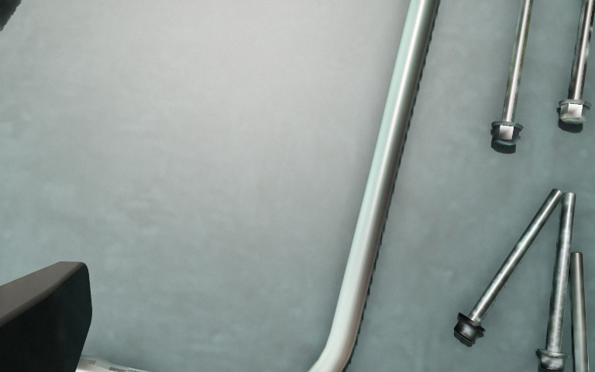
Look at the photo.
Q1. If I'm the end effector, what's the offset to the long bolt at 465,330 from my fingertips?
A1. Approximately 0.043 meters to the right, 0.069 meters down and 0.104 meters forward.

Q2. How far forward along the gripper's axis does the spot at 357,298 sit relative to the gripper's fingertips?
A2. Around 0.108 meters to go.

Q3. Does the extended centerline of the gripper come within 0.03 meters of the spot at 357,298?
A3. no

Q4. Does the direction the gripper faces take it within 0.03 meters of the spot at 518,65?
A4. no

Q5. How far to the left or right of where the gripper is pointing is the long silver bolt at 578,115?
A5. 0.081 meters to the right to line up with the long silver bolt at 578,115.

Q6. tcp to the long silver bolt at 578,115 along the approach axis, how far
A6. 0.132 meters from the fingertips.

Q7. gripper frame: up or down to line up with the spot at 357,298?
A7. To aim directly at the spot at 357,298, the end effector must shift, in its own frame, down.

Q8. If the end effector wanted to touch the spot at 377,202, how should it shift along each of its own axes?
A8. In the end effector's own frame, reaching the spot at 377,202 takes a move of 0.014 meters to the right, 0.030 meters down and 0.120 meters forward.

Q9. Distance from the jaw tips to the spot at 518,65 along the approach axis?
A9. Approximately 0.142 meters.

